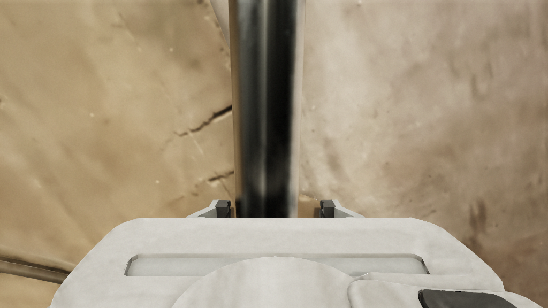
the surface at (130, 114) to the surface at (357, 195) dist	229 millimetres.
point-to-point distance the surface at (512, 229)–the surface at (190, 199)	344 millimetres.
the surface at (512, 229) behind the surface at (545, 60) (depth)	44 millimetres.
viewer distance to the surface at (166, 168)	223 millimetres.
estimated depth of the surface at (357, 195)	245 millimetres.
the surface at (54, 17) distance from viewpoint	189 millimetres.
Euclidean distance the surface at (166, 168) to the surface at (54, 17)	147 millimetres.
